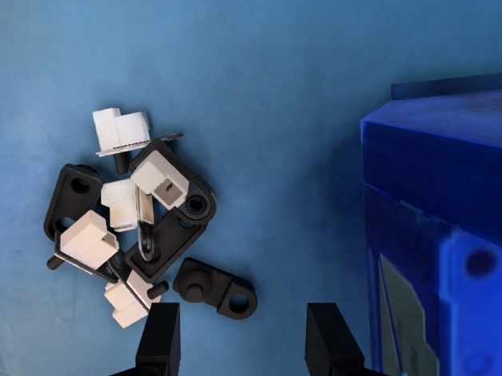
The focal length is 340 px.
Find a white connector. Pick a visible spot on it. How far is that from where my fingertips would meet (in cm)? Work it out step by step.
Where the fingertips would meet: pixel (243, 335), depth ≈ 9.6 cm
White connector: pixel (156, 170), depth ≈ 14.1 cm
Forward = object depth − fingertip depth = 14.1 − 9.6 = 4.5 cm
Right of the fingertips ≈ -3.2 cm
Down from the fingertips ≈ -4.2 cm
Distance = √(forward² + right² + down²) = √(4.5² + (-3.2)² + (-4.2)²) = 6.9 cm
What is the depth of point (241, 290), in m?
0.183
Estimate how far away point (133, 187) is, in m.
0.167
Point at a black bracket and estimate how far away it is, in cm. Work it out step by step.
Position in the image: (198, 273)
Edges: (176, 274), (257, 307)
Size in pixels = √((257 − 176)² + (307 − 274)²) = 87 px
Actual size ≈ 4.7 cm
Distance = focal length × actual size / size in pixels = 340 × 4.7 / 87 = 18.4 cm
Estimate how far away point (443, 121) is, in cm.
10.0
